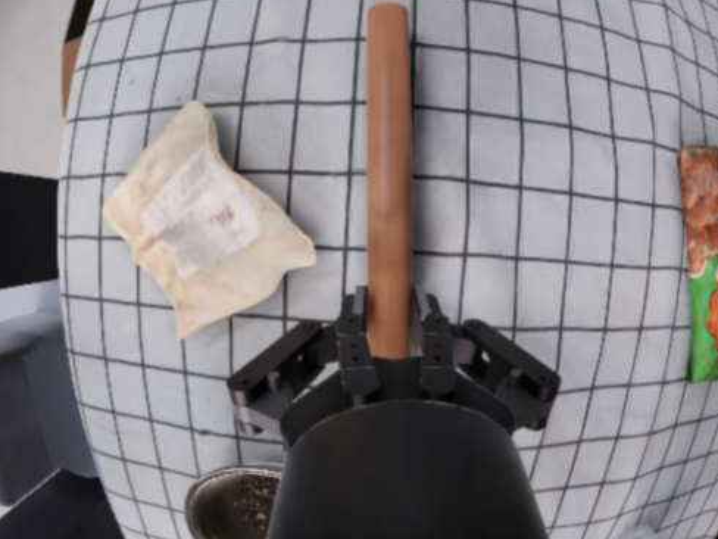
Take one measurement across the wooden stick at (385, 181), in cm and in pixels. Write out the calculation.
Real span ≈ 2.5 cm
Opposite edges: (366, 181), (411, 181)
Apparent span = 411 - 366 = 45 px
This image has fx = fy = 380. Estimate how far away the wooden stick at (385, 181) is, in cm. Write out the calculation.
Depth = focal length * real span / apparent span = 380 * 2.5 / 45 = 21.1 cm
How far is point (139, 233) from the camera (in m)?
0.22
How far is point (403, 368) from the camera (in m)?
0.15
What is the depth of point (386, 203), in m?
0.20
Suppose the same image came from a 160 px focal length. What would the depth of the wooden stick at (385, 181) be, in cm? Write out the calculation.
Depth = focal length * real span / apparent span = 160 * 2.5 / 45 = 8.9 cm
